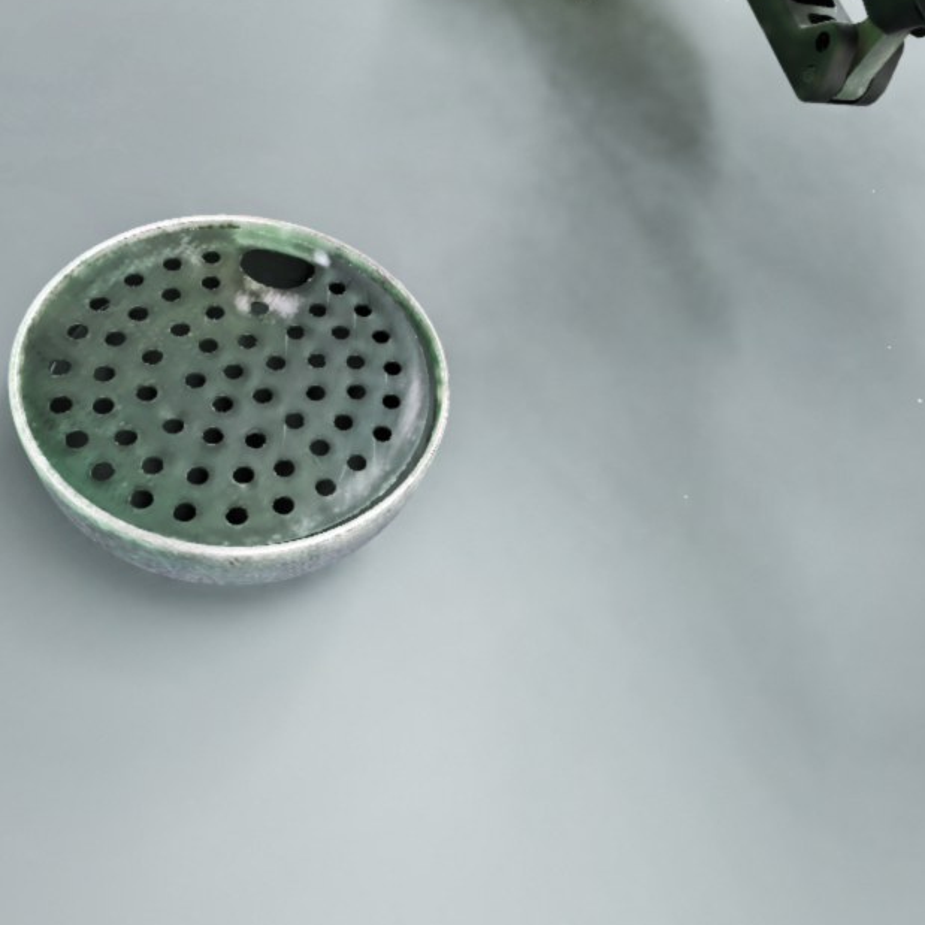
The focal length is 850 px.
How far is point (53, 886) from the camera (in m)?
0.151
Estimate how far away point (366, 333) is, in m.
0.196
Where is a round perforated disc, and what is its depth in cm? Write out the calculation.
Location: (402, 429)
Opposite edges: (20, 387), (428, 387)
Apparent size = 428 - 20 = 408 px
Actual size ≈ 8.2 cm
Depth = focal length · actual size / apparent size = 850 · 8.2 / 408 = 17.1 cm
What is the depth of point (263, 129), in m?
0.279
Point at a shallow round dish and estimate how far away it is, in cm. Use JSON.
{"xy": [263, 556], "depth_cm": 15.8}
